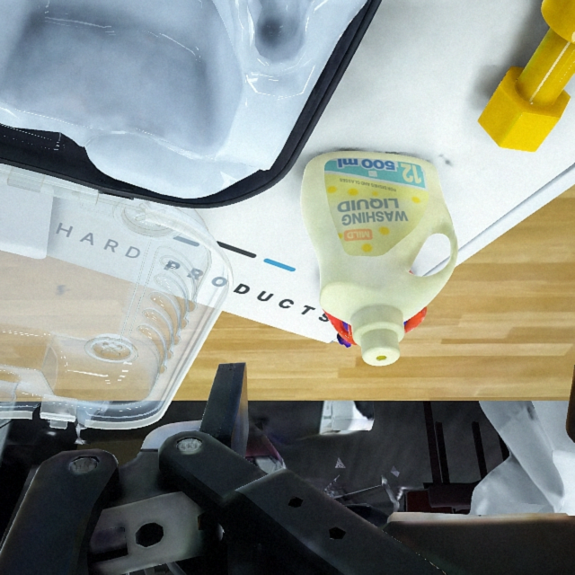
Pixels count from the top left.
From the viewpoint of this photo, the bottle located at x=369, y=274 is 0.221 metres away.
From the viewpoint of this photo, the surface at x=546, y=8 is 0.190 metres away.
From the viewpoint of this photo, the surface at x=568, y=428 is 0.159 metres away.
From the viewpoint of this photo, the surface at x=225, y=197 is 0.223 metres away.
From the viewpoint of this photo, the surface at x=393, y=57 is 0.223 metres away.
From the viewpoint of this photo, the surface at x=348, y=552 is 0.080 metres away.
